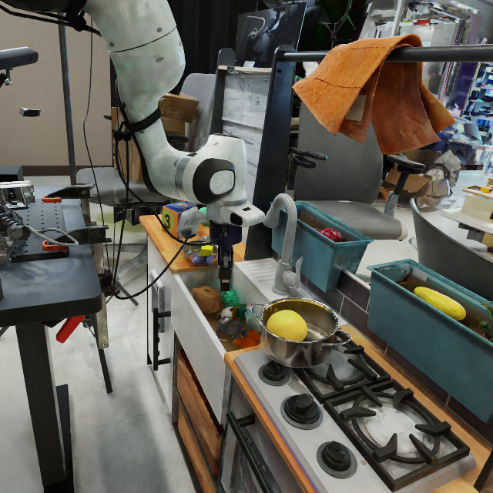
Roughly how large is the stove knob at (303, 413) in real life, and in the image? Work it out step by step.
Real size ≈ 4.6 cm
Edge pixels: (294, 395), (309, 424)
Size in pixels = sqrt((309 - 294)^2 + (424 - 395)^2) = 33 px
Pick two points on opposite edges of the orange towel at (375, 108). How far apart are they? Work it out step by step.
Real size ≈ 20.1 cm
Edge pixels: (348, 43), (394, 153)
Size in pixels = sqrt((394 - 348)^2 + (153 - 43)^2) = 119 px
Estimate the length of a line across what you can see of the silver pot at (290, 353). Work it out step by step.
Real size ≈ 13.0 cm
Edge pixels: (262, 342), (337, 316)
Size in pixels = sqrt((337 - 262)^2 + (342 - 316)^2) = 79 px
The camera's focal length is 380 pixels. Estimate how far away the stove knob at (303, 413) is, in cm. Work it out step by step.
Distance = focal length * real size / size in pixels = 380 * 4.6 / 33 = 53.0 cm
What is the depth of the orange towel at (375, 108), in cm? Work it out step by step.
Distance = focal length * real size / size in pixels = 380 * 20.1 / 119 = 64.2 cm
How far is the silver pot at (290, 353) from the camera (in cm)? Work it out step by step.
Distance = focal length * real size / size in pixels = 380 * 13.0 / 79 = 62.5 cm
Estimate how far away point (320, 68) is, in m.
0.674
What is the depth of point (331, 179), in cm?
194.8
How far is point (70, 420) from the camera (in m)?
1.181
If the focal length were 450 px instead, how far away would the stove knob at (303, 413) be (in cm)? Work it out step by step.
Distance = focal length * real size / size in pixels = 450 * 4.6 / 33 = 62.7 cm
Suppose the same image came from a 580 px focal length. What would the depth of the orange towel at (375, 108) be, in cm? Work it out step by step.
Distance = focal length * real size / size in pixels = 580 * 20.1 / 119 = 98.0 cm
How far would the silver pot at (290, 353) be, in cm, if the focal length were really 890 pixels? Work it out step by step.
Distance = focal length * real size / size in pixels = 890 * 13.0 / 79 = 146.5 cm
